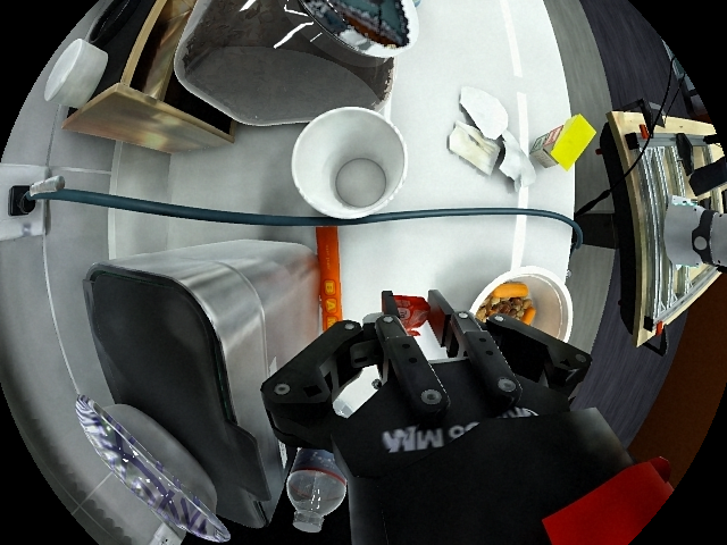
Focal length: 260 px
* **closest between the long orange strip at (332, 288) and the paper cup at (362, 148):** The paper cup.
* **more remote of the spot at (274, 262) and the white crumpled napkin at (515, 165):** The white crumpled napkin at (515, 165).
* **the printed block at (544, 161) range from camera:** 25.6 cm.
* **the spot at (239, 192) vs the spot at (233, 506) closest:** The spot at (233, 506).
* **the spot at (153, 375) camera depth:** 10.9 cm.
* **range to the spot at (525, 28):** 22.4 cm.
